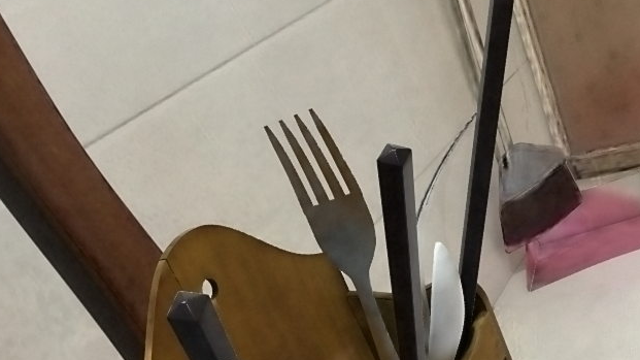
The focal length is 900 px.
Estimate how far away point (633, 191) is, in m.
1.655
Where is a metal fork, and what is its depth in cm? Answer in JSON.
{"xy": [339, 221], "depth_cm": 36.5}
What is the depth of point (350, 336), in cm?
37.6
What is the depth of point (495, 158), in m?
1.646
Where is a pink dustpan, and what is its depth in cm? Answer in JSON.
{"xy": [597, 231], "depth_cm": 167.8}
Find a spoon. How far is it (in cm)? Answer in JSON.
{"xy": [451, 326], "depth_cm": 31.8}
